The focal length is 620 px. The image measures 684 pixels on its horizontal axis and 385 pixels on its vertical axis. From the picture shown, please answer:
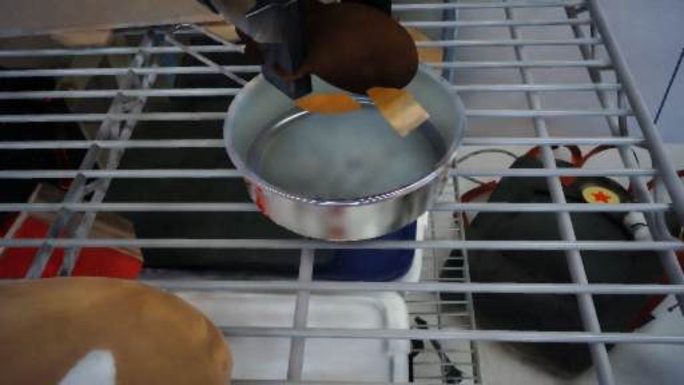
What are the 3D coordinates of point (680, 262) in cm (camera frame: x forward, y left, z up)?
(104.6, -57.5, -11.9)

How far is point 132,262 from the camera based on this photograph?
0.458m

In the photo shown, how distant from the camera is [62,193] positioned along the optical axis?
52.4 centimetres

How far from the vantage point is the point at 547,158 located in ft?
0.904

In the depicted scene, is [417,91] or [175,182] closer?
[417,91]

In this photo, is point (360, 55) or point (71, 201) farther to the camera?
point (71, 201)

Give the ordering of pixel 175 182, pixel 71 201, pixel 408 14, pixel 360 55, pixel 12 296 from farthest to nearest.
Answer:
pixel 408 14 → pixel 175 182 → pixel 71 201 → pixel 360 55 → pixel 12 296

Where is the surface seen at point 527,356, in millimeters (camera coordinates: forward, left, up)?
(954, -287, -254)

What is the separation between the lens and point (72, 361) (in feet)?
0.494

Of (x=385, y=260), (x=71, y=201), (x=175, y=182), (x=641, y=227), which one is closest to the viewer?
(x=71, y=201)

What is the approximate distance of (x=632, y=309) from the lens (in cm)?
94.8

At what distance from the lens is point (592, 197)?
100.9 centimetres

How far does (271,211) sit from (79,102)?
3.893 ft

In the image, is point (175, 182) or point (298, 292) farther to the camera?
point (175, 182)

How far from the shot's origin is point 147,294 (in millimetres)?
170

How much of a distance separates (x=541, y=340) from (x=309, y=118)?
14.6 centimetres

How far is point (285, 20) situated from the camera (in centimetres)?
19.5

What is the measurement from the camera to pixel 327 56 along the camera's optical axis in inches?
8.13

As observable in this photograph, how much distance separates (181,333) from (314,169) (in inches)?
4.66

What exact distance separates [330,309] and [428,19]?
2.016 feet

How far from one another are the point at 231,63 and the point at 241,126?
32.07 inches

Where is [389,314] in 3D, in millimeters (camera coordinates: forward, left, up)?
(704, -54, -140)

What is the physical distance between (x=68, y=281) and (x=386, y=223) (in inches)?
4.47
